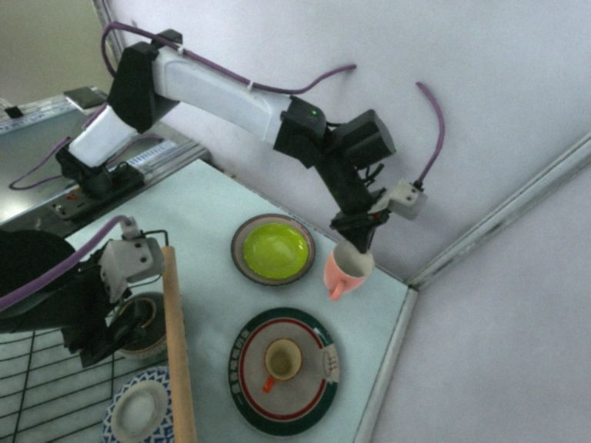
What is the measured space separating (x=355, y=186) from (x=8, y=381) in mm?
632

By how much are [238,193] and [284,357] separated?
1.434 ft

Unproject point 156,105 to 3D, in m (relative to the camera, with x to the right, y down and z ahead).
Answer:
(-0.206, -0.172, 0.361)

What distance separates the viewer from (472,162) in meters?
0.397

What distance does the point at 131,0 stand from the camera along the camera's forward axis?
1.919ft

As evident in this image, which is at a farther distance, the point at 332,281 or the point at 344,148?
the point at 332,281

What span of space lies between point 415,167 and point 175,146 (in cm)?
70.4

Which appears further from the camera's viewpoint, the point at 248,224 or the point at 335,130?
the point at 248,224

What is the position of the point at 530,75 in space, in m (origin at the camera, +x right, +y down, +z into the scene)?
(0.292, -0.181, 0.302)

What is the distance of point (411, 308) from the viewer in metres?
0.580

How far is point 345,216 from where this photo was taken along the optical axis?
409 millimetres

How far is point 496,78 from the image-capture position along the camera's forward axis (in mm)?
320

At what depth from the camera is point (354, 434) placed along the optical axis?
1.343 feet

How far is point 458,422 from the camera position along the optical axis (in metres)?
0.274

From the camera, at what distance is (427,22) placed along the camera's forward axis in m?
0.324

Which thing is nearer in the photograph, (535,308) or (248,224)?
(535,308)

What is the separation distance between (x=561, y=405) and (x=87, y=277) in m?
0.475
